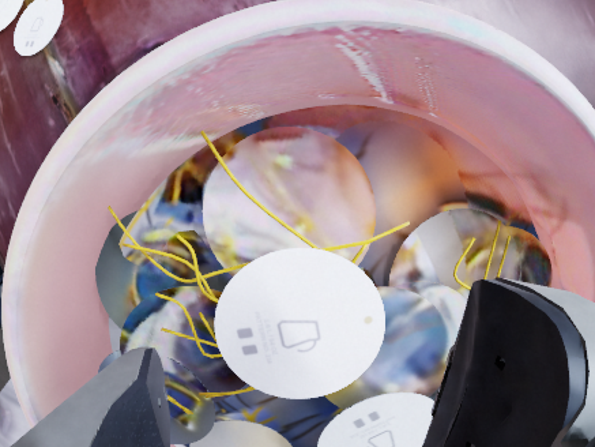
How far into the scene is the spot at (170, 341), counting from the camera, in inches? Answer: Around 4.0 inches.
Find the distance between the spot at (380, 312) and the camera. (Unit: inches) Answer: Around 3.7 inches.
How far from the round white tag at (282, 307) is the spot at (37, 329), in inches? Answer: Around 3.0 inches.
Tell me how far it is between the spot at (135, 173) and the spot at (210, 352). (Unit: inches) Answer: Around 2.6 inches.
Say the depth of the round white tag at (282, 307). (Unit: inches) Answer: Around 3.6 inches.
The spot at (210, 352) or the spot at (37, 329): which one is farther away from the camera? Answer: The spot at (210, 352).
